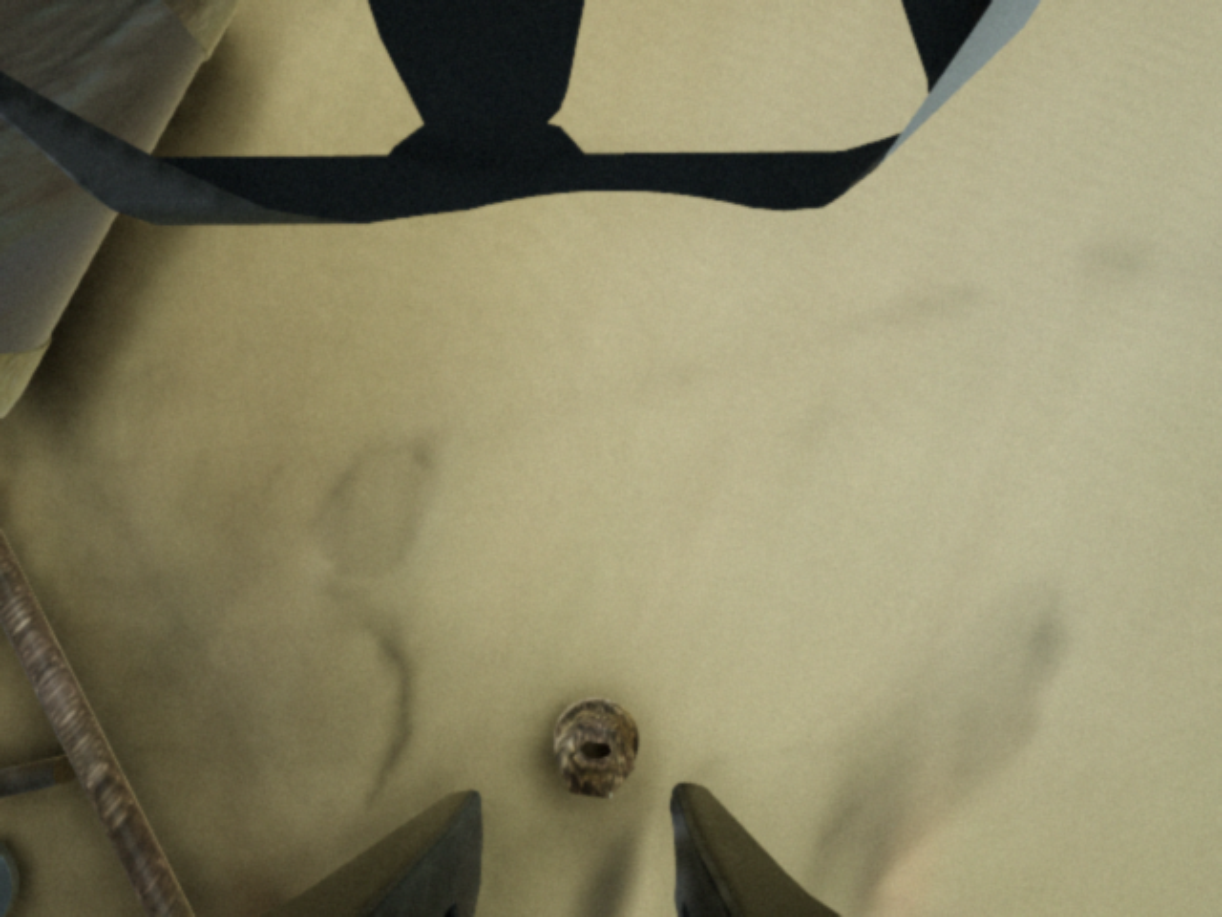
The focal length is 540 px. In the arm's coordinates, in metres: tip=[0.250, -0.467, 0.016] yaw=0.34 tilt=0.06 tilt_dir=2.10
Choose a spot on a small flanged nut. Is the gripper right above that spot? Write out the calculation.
Small flanged nut: at (594, 711)
Going straight down, the gripper lands at: (581, 776)
Offset right in the image ≈ 0.002 m
Offset up in the image ≈ 0.012 m
Image right, in the arm's axes = (cos(yaw), sin(yaw)) = (cos(0.34), sin(0.34)) = (0.943, 0.333)
Image up, in the arm's axes = (-sin(yaw), cos(yaw)) = (-0.333, 0.943)
Move = offset right × image right + offset up × image up = 0.002 × (0.943, 0.333) + 0.012 × (-0.333, 0.943) = (-0.002, 0.012) m
Goal = tip + move = (0.250, -0.467) + (-0.002, 0.012) = (0.248, -0.455) m
Length of the move = √((-0.002)² + 0.012²) = 0.012 m
Lined up (within 0.02 m)? 0.012 < 0.02, so yes
